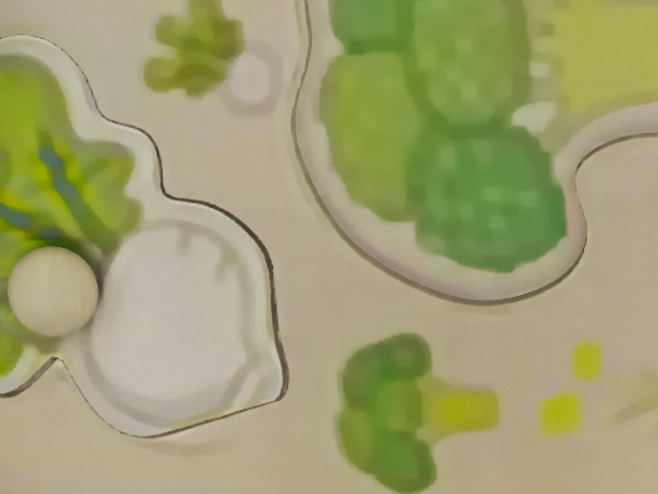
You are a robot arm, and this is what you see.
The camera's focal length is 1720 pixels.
From the look of it, the spot at (141, 9) is twenty-four centimetres from the camera.
From the look of it, the spot at (374, 201) is twenty-five centimetres from the camera.
From the look of it, the spot at (113, 20) is twenty-five centimetres from the camera.
From the look of it, the spot at (310, 154) is twenty-five centimetres from the camera.
From the look of it, the spot at (125, 179) is twenty-five centimetres from the camera.
